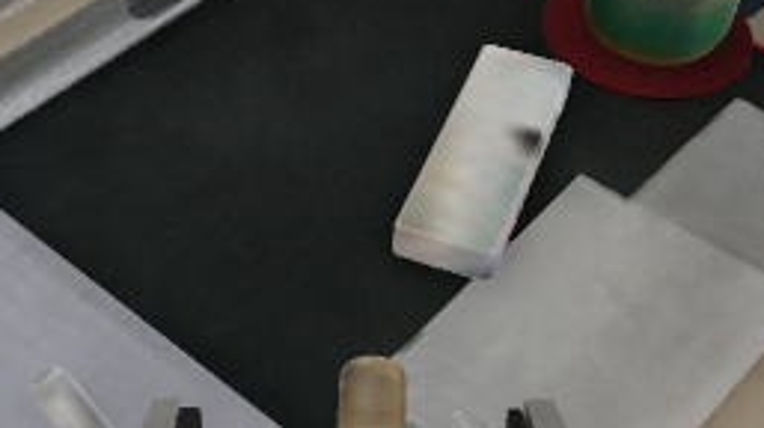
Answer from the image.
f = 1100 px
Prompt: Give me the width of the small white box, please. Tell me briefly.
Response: I'd put it at 0.037 m.

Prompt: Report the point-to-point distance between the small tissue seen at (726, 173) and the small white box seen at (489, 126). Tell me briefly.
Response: Estimated: 0.090 m.

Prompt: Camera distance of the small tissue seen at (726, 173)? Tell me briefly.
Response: Its depth is about 0.403 m.

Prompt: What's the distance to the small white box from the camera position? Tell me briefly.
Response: Maybe 0.398 m.

